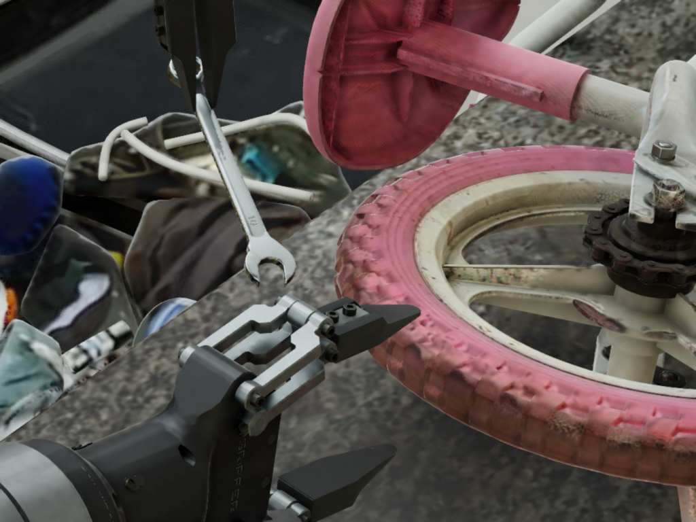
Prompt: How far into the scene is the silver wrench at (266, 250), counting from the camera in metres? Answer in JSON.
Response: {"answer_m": 1.2}

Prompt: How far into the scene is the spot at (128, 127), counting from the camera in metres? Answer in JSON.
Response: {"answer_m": 2.5}

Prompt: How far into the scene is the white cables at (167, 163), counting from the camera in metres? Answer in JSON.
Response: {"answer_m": 2.5}

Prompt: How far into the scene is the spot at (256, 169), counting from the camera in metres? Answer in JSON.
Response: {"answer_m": 2.5}

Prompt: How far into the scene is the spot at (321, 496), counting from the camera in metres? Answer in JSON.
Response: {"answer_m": 1.0}

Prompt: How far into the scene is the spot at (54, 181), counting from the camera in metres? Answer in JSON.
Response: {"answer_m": 2.5}

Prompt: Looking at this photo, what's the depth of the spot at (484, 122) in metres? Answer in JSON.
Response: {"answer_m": 1.5}

